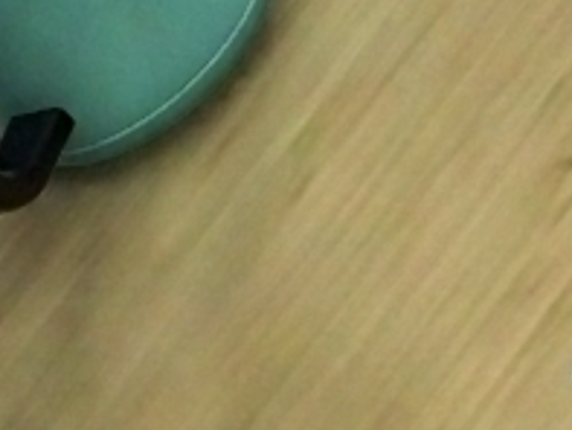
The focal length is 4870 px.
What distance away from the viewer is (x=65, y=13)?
1192mm

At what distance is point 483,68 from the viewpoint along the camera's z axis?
116.5cm

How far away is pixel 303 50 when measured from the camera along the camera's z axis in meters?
1.214

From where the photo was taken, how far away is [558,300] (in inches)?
43.05

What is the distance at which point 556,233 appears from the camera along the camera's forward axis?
1.109 metres

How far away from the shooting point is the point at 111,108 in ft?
3.975
